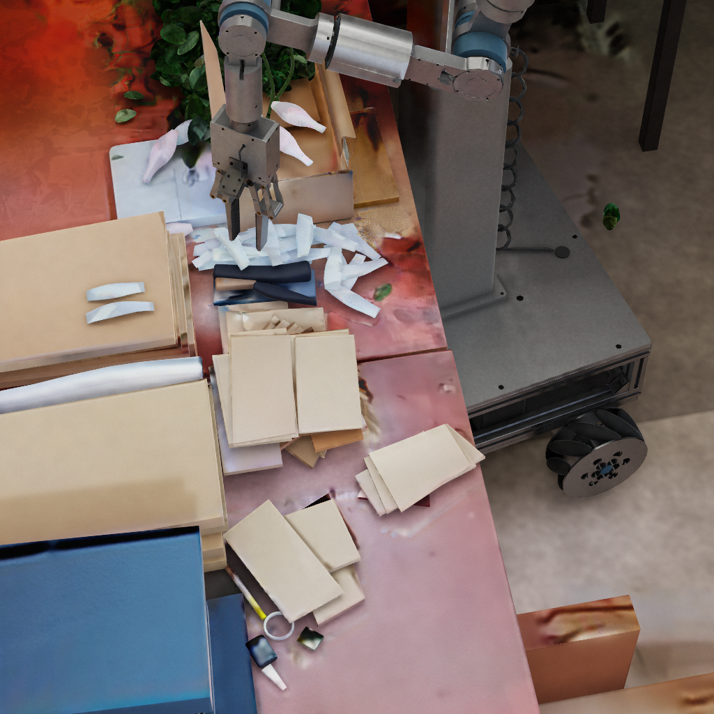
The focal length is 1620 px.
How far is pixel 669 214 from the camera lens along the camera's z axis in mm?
3493

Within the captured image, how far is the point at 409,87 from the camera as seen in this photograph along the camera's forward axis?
256.2 centimetres

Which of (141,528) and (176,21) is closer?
(141,528)

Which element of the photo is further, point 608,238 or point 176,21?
point 608,238

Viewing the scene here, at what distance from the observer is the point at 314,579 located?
2.015m

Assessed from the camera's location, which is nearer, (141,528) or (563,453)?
(141,528)

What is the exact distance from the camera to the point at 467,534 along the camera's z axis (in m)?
2.076

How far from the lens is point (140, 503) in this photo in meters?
2.006

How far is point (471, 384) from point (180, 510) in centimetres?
93.5

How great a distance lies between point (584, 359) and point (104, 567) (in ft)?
4.010

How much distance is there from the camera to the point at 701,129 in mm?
3645

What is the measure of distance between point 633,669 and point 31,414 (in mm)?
1278

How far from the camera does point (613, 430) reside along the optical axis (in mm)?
2943

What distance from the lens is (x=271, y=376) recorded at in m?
2.138

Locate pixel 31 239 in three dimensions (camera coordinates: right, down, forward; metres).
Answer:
(-0.452, -0.163, 2.246)

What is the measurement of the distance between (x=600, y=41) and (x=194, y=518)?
2201mm

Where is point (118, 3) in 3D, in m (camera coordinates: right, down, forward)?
(-0.398, -0.588, 2.692)

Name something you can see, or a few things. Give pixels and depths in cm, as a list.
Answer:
- white strip (307, 229): 233.6 cm
- small card (285, 570): 202.2 cm
